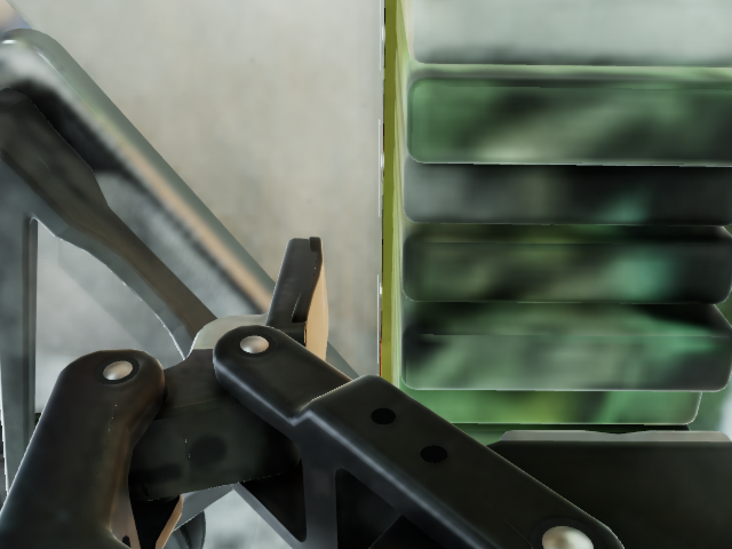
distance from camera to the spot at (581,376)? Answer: roughly 14 centimetres
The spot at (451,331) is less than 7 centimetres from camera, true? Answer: nope
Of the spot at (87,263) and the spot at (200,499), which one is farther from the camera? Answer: the spot at (87,263)
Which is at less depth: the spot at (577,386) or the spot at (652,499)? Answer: the spot at (652,499)
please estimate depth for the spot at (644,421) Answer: roughly 16 centimetres
